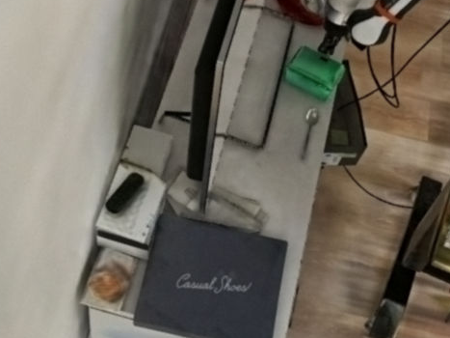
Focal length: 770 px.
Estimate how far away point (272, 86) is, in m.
2.13
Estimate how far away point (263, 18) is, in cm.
225.6
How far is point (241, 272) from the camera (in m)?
1.77
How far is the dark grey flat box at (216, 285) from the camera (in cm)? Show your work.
Physical span ≈ 30.8 cm
Opposite edges: (145, 269), (278, 299)
Apparent span = √((278 - 145)² + (299 - 269)²) = 136 px
Depth = focal length × physical span / apparent span = 770 × 30.8 / 136 = 174.4 cm
